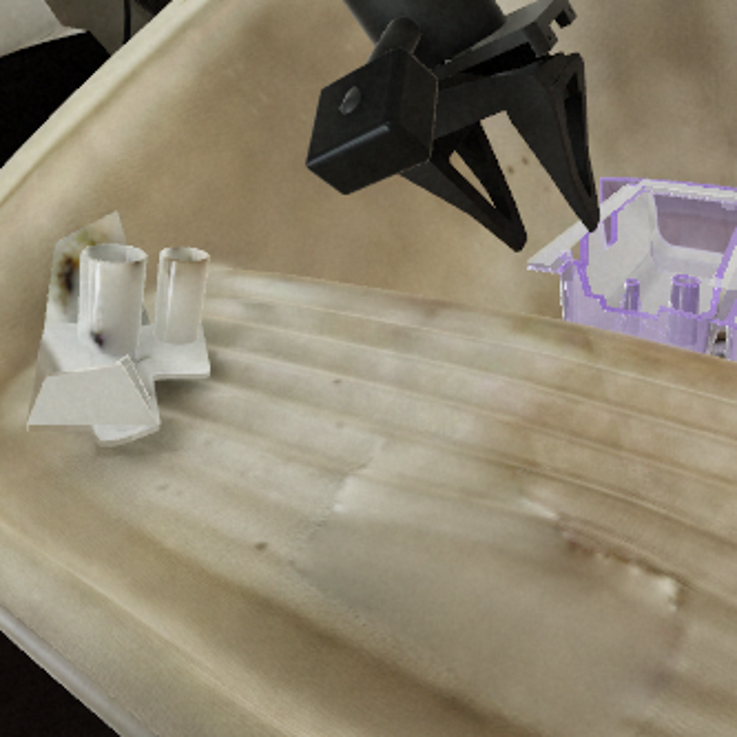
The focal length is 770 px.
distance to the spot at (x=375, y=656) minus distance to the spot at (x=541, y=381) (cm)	-10
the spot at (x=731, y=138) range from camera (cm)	46
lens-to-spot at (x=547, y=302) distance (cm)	56
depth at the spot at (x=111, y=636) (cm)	16
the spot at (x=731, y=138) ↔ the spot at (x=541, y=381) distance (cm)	31
